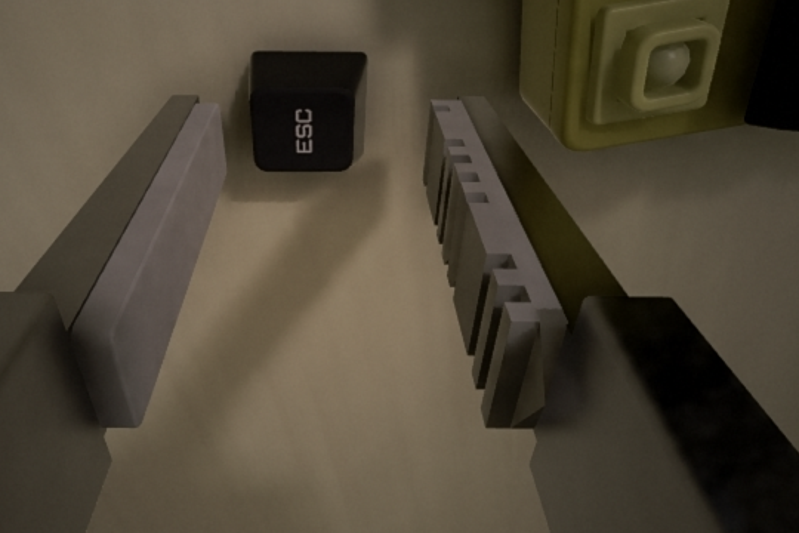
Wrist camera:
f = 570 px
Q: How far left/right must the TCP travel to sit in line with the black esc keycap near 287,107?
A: Just about 0.006 metres to the left.
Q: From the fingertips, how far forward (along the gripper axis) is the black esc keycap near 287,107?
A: That'd be 0.005 metres.
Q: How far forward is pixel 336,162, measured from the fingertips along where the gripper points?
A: Around 0.005 metres to go.
